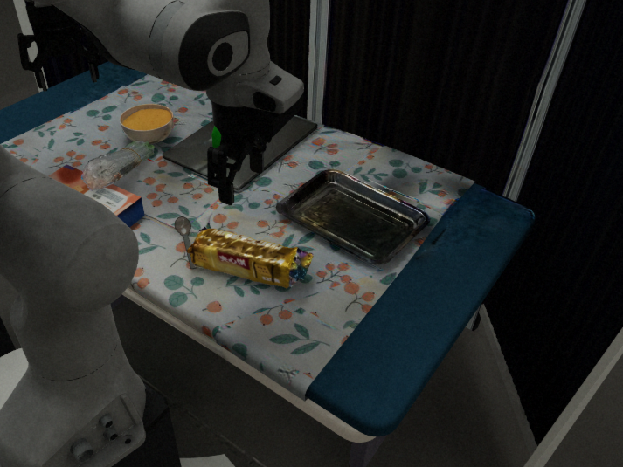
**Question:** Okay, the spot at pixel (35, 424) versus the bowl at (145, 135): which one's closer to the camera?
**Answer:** the spot at pixel (35, 424)

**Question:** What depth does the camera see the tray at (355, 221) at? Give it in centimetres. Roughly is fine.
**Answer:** 114 cm

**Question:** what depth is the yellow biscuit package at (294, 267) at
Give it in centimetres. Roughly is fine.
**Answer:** 97 cm

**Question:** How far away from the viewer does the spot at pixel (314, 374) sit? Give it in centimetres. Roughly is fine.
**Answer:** 88 cm

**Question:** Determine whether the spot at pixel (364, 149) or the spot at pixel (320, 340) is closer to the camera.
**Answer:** the spot at pixel (320, 340)

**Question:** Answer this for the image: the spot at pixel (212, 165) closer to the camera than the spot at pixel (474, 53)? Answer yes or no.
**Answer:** yes

